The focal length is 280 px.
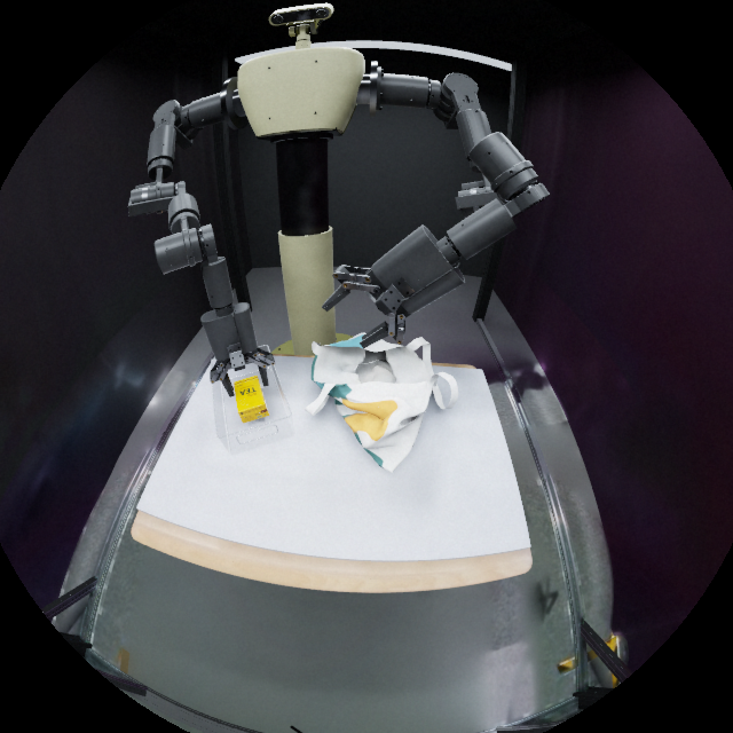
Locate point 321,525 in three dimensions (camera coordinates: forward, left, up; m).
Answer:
(0.433, 0.079, -0.278)

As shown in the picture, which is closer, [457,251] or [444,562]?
[457,251]

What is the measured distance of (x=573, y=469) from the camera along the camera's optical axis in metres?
1.154

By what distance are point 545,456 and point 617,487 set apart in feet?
1.479

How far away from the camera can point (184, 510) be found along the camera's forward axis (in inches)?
16.44

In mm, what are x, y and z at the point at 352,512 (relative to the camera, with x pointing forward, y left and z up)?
(455, 26, -261)

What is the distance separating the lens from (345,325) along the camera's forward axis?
207.9 centimetres

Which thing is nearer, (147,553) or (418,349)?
(147,553)

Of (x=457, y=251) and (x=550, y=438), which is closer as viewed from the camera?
(x=457, y=251)

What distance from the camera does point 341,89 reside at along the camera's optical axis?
1.333ft

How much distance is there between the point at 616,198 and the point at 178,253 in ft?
5.974

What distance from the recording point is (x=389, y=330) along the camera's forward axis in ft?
1.409

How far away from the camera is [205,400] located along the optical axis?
63.7 cm

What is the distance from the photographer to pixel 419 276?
0.356m

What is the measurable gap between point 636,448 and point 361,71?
1.661 metres

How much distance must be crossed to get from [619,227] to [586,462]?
4.174ft

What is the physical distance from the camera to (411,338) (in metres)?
1.980
